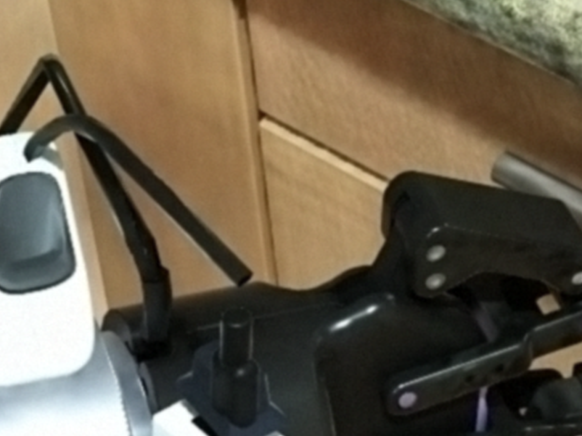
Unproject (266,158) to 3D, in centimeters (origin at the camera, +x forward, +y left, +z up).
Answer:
(104.1, 0.9, 2.1)

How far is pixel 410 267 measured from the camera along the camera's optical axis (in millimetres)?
766

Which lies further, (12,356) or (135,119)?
(135,119)

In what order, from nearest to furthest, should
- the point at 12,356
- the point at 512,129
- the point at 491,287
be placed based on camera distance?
the point at 12,356 < the point at 491,287 < the point at 512,129

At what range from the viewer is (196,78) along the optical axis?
103.7 cm

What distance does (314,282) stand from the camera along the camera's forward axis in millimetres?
1075

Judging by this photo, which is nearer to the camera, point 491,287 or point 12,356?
point 12,356

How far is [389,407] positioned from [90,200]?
38.3cm

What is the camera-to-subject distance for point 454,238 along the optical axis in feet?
2.50

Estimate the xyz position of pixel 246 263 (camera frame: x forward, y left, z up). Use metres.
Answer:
(1.099, 0.017, -0.017)

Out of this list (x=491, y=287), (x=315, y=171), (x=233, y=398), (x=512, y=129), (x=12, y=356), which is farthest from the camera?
(x=315, y=171)

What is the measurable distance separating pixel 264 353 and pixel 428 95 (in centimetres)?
20.7

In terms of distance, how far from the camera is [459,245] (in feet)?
2.50

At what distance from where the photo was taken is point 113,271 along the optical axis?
46.29 inches

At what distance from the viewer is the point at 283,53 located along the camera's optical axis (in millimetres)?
992

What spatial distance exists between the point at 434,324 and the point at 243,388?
12.9 cm

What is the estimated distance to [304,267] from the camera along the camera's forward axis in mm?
1073

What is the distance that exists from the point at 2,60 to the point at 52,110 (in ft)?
0.15

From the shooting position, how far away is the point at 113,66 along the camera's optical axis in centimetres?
107.1

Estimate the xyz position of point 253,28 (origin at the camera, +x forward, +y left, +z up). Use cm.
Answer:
(99.4, 1.3, 6.5)

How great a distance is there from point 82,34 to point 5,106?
0.132ft

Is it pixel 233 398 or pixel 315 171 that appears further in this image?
pixel 315 171

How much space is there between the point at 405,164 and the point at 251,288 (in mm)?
208
